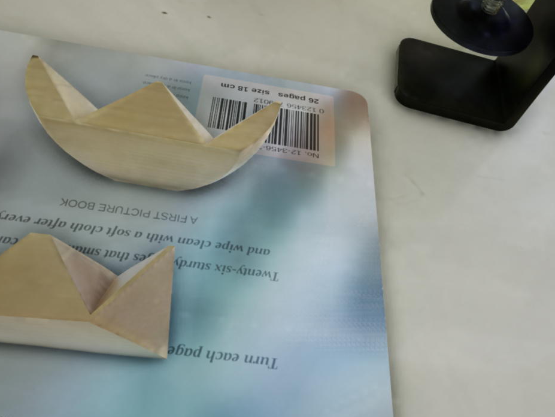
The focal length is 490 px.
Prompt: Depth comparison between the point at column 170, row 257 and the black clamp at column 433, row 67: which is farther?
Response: the black clamp at column 433, row 67

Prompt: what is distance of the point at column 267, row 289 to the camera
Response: ~142 mm

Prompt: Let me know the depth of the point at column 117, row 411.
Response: ~117 mm

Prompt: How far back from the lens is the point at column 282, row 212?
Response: ~158 mm

